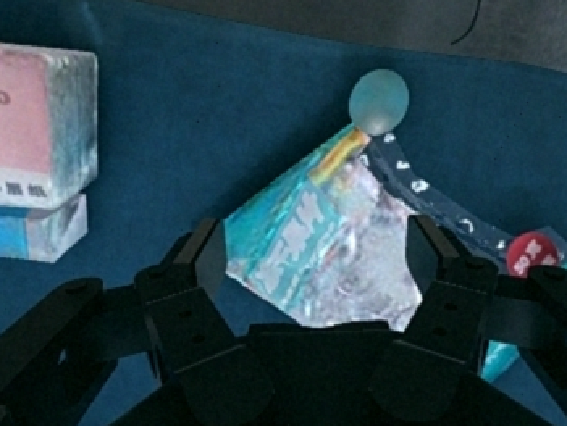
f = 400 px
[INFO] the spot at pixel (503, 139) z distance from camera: 22.8 cm
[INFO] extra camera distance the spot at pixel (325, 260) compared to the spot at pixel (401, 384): 17.0 cm
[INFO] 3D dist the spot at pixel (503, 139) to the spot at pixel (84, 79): 24.0 cm
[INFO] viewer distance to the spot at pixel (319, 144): 23.8 cm
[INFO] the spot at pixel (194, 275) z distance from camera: 12.1 cm
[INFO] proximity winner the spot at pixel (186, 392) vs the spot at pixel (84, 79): The spot at pixel (186, 392)
